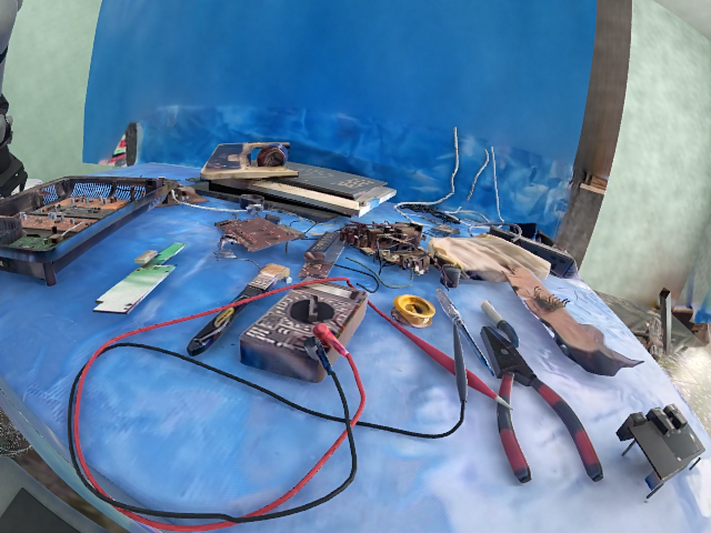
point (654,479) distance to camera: 4 inches
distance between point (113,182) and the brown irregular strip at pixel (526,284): 29 inches
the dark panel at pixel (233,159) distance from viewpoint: 25 inches
